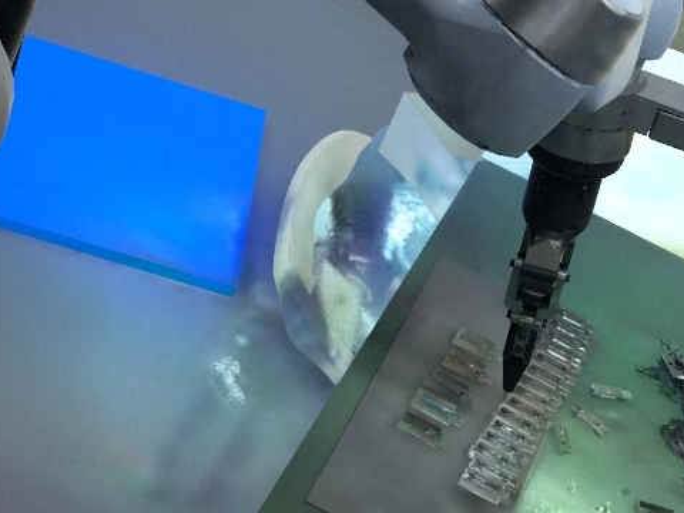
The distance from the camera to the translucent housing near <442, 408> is 6.8 ft.
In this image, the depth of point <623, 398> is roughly 7.2 ft.
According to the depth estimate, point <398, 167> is 11.5 ft from the camera.
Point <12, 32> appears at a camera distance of 6.4 ft.
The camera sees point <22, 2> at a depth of 6.3 ft.
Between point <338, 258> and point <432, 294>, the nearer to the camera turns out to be point <432, 294>.
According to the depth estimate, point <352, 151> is 12.0 ft from the camera.
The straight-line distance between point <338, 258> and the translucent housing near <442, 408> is 4.1 ft.
